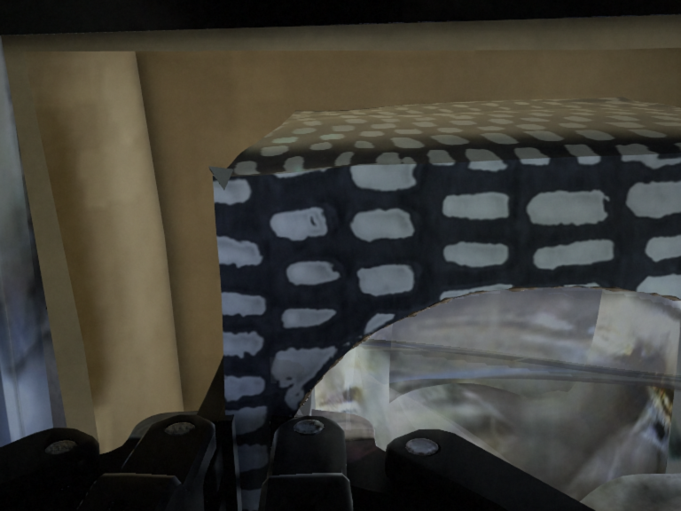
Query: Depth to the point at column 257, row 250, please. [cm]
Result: About 12.5 cm.
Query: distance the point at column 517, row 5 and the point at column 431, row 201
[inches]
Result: About 4.9 in.
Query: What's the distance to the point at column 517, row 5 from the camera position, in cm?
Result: About 22.0 cm.
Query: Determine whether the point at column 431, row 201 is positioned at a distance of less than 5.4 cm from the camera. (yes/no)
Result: No.
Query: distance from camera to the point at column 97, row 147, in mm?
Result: About 292 mm.
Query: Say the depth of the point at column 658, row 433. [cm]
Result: About 18.0 cm.
